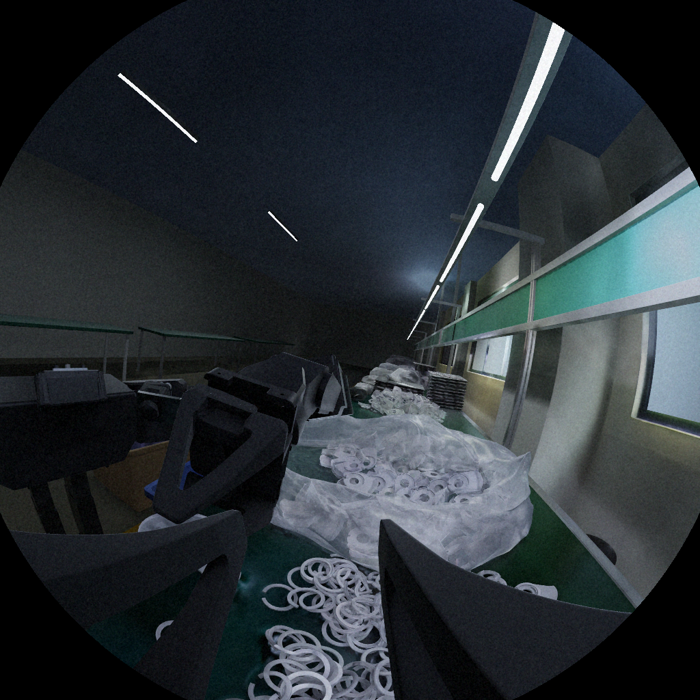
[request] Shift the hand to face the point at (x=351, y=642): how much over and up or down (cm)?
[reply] Getting the TCP in line with the point at (x=351, y=642) takes 1.4 centimeters to the right and 29.4 centimeters down.
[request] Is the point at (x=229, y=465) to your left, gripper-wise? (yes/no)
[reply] Yes.
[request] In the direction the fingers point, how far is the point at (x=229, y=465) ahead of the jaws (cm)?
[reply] Depth-wise, along the approach, the point at (x=229, y=465) lies in front of the fingers by 4.5 centimeters.
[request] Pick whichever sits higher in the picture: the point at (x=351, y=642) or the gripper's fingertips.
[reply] The gripper's fingertips are higher in the picture.
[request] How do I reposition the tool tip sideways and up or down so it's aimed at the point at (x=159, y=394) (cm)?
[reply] The sideways and vertical offset from the gripper's axis to the point at (x=159, y=394) is 13.8 centimeters to the left and 1.6 centimeters up.
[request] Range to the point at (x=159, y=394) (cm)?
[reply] The camera is separated from the point at (x=159, y=394) by 17.0 centimeters.
